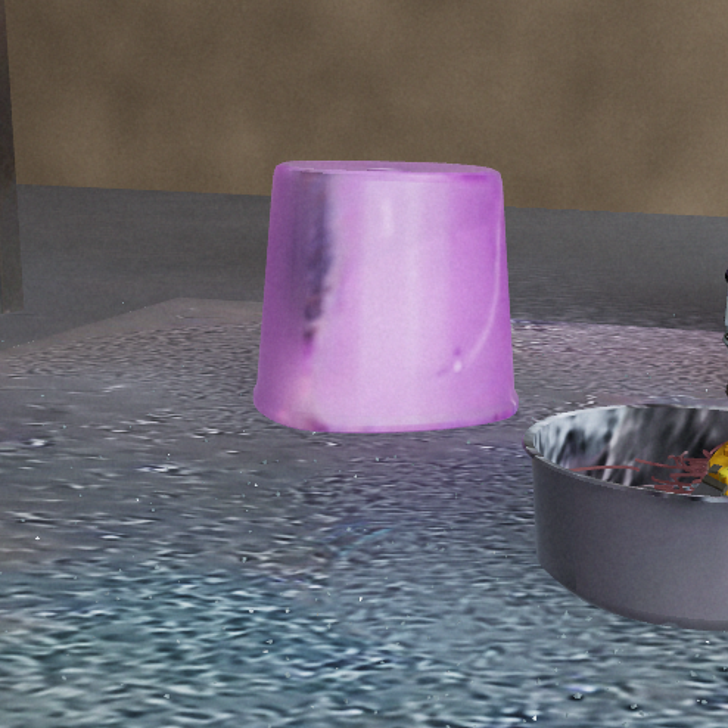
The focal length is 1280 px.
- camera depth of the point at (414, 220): 115.0 cm
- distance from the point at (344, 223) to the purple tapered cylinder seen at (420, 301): 9.6 cm
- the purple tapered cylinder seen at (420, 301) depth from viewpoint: 115.9 cm
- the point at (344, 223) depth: 114.4 cm
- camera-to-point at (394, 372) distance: 116.0 cm
